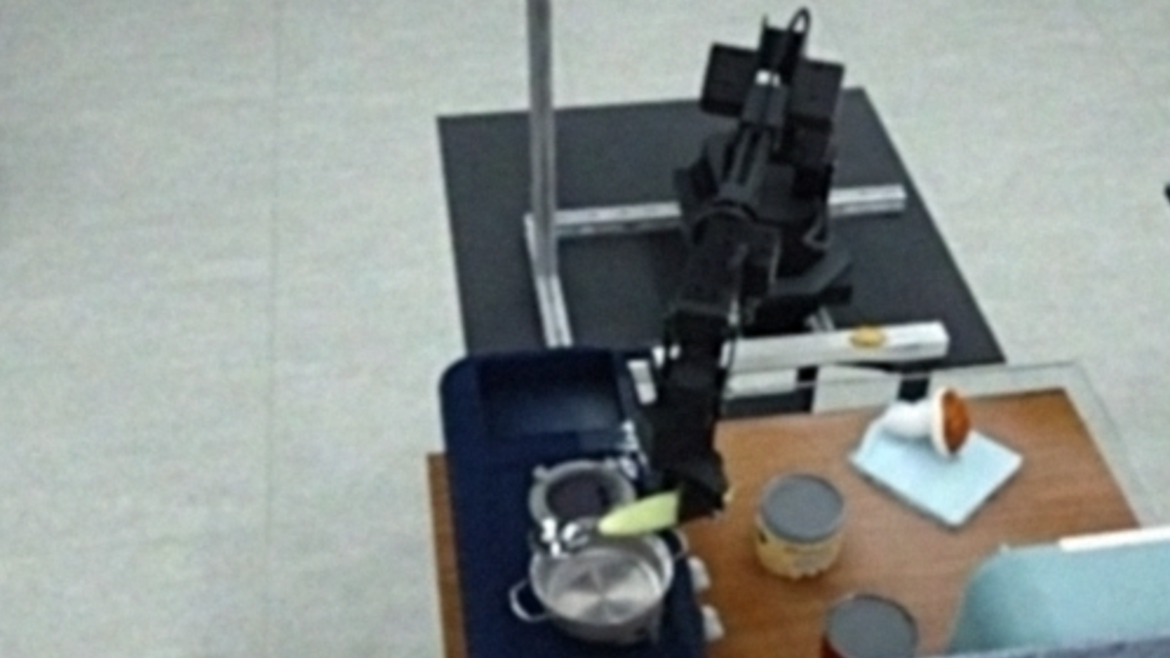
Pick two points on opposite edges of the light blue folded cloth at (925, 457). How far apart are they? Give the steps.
Actual size ≈ 12.1 cm
Edge pixels: (871, 425), (988, 495)
Size in pixels = √((988 - 871)² + (495 - 425)²) = 136 px
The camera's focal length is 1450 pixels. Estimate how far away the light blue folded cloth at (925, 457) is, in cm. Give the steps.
Depth = focal length × actual size / size in pixels = 1450 × 12.1 / 136 = 129.0 cm
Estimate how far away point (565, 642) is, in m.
1.042
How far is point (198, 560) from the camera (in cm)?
206.5
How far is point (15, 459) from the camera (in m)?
2.200
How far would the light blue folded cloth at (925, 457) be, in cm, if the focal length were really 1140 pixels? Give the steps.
Depth = focal length × actual size / size in pixels = 1140 × 12.1 / 136 = 101.4 cm
